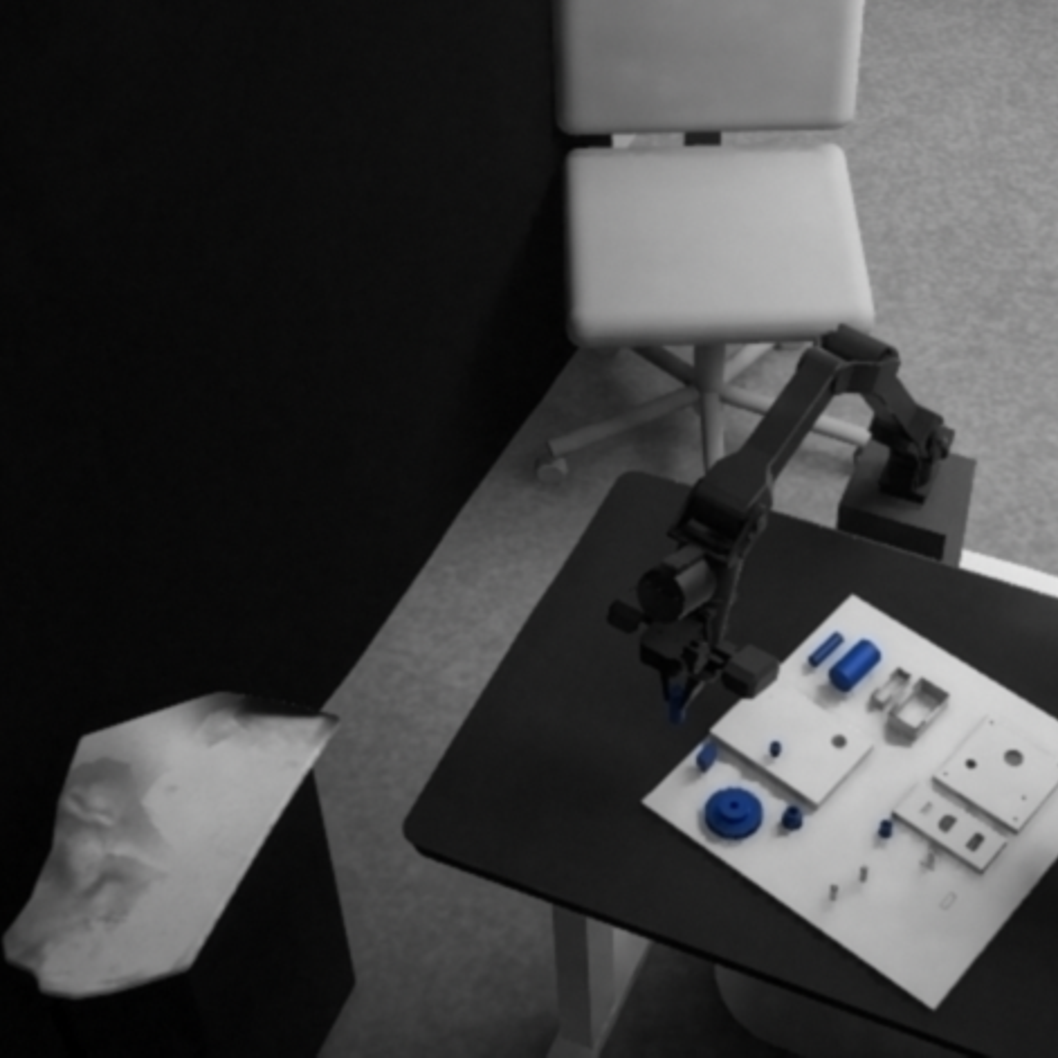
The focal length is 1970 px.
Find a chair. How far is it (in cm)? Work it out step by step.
Location: (764, 232)
Opposite edges: (564, 198), (853, 198)
Size in pixels = 853 - 564 = 289 px
Real size ≈ 50.6 cm
Depth = focal length · real size / size in pixels = 1970 · 50.6 / 289 = 344.9 cm
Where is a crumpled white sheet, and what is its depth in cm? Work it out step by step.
Location: (189, 789)
Opposite edges: (47, 995), (233, 694)
Size in pixels = √((233 - 47)² + (995 - 694)²) = 354 px
Real size ≈ 43.8 cm
Depth = focal length · real size / size in pixels = 1970 · 43.8 / 354 = 243.7 cm
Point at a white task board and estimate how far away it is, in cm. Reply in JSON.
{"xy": [924, 740], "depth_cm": 219.0}
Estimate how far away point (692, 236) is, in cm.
337.0
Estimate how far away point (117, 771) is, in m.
2.445
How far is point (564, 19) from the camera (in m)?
3.315
